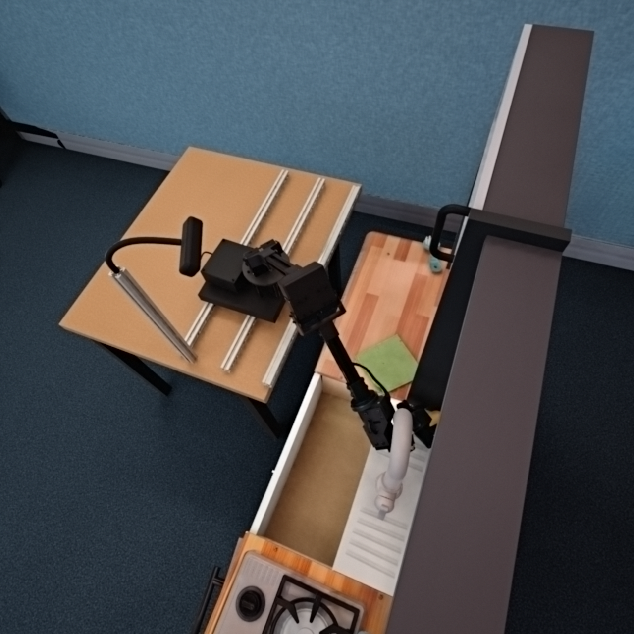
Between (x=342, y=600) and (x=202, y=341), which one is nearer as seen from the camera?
(x=342, y=600)

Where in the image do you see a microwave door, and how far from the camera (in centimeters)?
(491, 146), 44.1 centimeters

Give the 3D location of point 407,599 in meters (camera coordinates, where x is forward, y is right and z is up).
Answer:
(0.265, 0.057, -0.176)

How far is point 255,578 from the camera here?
0.737 meters

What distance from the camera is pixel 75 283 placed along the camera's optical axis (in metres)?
1.788

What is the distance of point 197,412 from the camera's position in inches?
58.13

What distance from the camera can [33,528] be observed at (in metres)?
1.338

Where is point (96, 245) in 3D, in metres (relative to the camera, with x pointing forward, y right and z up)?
(1.877, -0.973, 0.314)

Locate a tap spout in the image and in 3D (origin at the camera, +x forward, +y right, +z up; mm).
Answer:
[403,437], at (614, 126, -174)

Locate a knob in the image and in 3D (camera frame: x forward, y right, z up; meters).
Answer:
[252,605], at (0.699, -0.106, -0.475)

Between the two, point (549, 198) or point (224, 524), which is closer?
point (549, 198)

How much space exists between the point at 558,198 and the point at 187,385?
53.89 inches

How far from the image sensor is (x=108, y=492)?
1373 millimetres

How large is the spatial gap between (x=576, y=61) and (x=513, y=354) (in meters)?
0.395

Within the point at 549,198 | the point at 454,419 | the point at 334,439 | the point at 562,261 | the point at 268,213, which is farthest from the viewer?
the point at 562,261

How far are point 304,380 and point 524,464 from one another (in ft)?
4.021

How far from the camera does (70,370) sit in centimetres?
159.4

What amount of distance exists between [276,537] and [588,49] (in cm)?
93.0

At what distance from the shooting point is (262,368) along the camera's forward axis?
933 mm

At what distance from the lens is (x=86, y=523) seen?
1333mm
